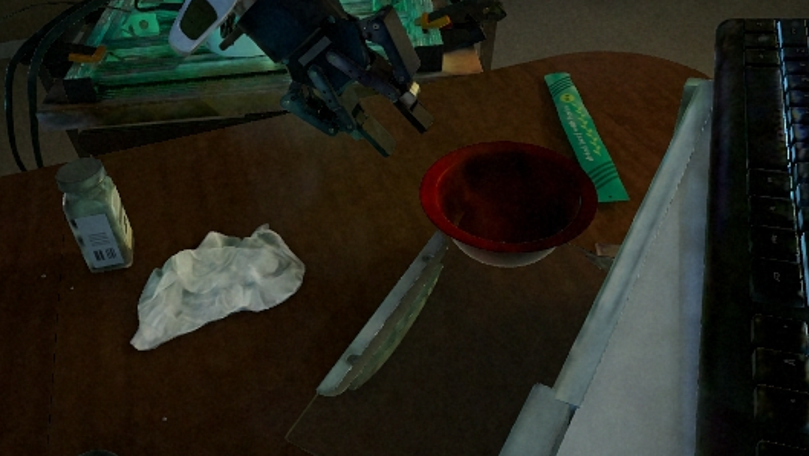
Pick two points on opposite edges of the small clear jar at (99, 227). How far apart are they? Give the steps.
Real size ≈ 5.0 cm
Edges: (76, 238), (126, 217)
Size in pixels = √((126 - 76)² + (238 - 217)²) = 54 px
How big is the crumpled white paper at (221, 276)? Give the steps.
Real size ≈ 14.8 cm
Edges: (137, 305), (291, 252)
Size in pixels = √((291 - 137)² + (305 - 252)²) = 163 px
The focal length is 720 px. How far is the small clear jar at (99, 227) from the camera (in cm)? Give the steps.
Depth = focal length × real size / size in pixels = 720 × 5.0 / 54 = 66.7 cm
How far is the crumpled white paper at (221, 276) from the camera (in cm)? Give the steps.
Depth = focal length × real size / size in pixels = 720 × 14.8 / 163 = 65.4 cm
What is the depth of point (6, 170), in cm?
228.8
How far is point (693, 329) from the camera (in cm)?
32.8
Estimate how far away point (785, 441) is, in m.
0.269
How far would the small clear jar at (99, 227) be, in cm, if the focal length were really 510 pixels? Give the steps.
Depth = focal length × real size / size in pixels = 510 × 5.0 / 54 = 47.2 cm
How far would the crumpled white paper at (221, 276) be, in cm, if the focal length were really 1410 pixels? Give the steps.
Depth = focal length × real size / size in pixels = 1410 × 14.8 / 163 = 128.0 cm
